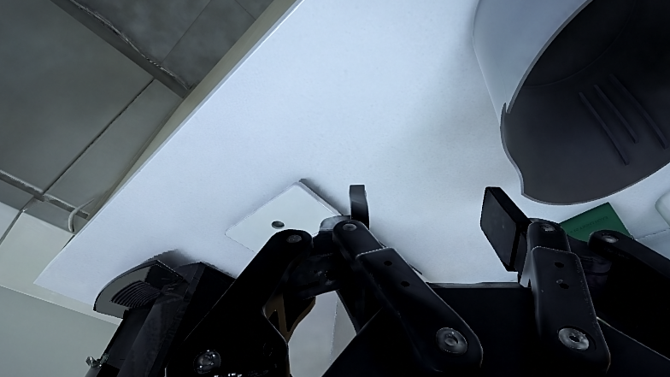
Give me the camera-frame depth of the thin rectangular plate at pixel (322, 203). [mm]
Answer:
The distance from the camera to the thin rectangular plate at pixel (322, 203) is 502 mm.
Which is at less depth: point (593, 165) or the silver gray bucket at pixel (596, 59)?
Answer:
From the camera's viewpoint, the closer of point (593, 165) and the silver gray bucket at pixel (596, 59) is point (593, 165).
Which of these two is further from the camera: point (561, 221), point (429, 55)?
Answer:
Measured from the camera, the farther of point (561, 221) and point (429, 55) is point (561, 221).
